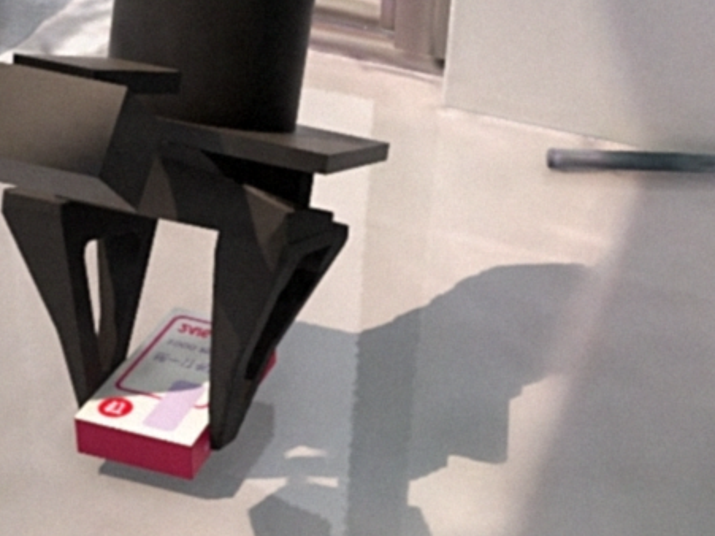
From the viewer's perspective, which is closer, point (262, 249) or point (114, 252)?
point (262, 249)

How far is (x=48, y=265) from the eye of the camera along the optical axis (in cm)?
37.6

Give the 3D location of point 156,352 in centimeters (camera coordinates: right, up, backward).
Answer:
(-6.5, -2.8, -42.3)

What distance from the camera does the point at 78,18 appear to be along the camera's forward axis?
0.694 meters

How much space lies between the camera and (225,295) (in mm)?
365

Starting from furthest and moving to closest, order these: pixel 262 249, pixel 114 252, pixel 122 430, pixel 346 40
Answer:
pixel 346 40 > pixel 114 252 > pixel 122 430 > pixel 262 249

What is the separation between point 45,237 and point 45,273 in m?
0.013

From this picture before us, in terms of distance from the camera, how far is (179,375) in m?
0.413

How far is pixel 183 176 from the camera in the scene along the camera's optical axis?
36.1 centimetres

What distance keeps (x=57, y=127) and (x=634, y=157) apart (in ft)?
1.273

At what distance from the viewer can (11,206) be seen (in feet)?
1.213

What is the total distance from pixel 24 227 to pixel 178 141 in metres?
0.053

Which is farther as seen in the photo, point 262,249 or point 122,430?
point 122,430

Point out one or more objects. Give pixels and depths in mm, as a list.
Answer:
- staple box [162,430]: 388 mm
- dark rod [560,160]: 614 mm

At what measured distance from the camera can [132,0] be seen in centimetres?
36.2

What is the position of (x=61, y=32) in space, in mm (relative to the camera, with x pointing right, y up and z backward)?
(-151, 121, -676)

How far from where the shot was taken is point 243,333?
0.369m

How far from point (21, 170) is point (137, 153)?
2.6 cm
